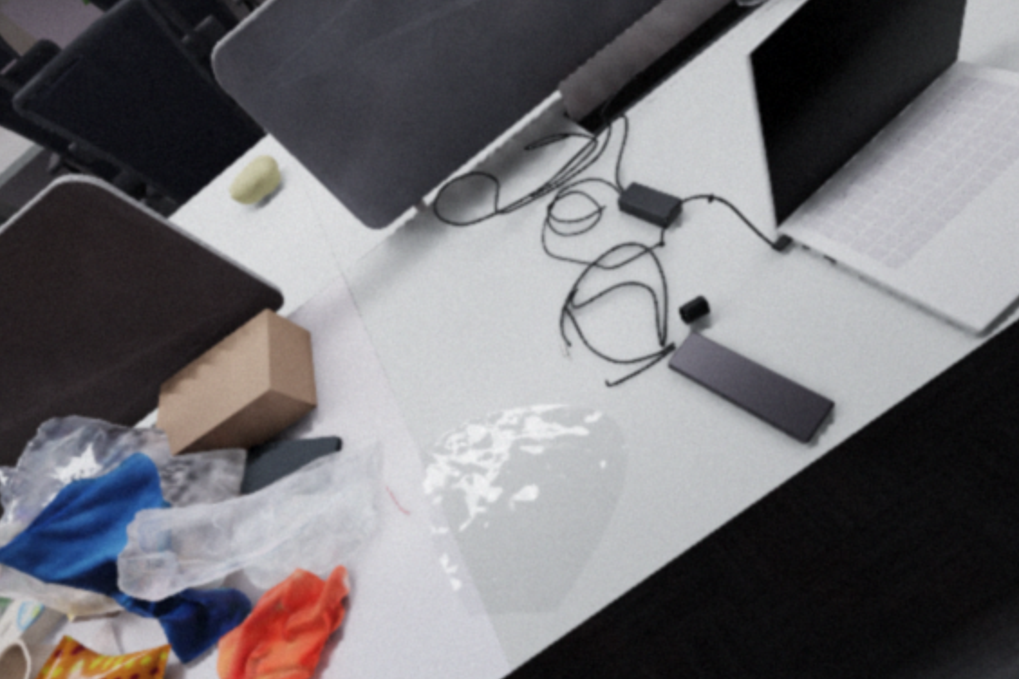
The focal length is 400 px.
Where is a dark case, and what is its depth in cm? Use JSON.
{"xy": [282, 455], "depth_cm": 63.6}
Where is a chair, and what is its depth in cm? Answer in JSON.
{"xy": [176, 111], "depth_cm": 133.9}
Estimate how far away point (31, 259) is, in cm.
52.9
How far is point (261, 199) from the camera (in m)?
1.014
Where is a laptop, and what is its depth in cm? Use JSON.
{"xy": [1016, 195], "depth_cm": 40.9}
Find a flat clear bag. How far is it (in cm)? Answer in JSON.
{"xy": [499, 495], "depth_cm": 49.3}
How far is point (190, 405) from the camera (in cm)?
64.4
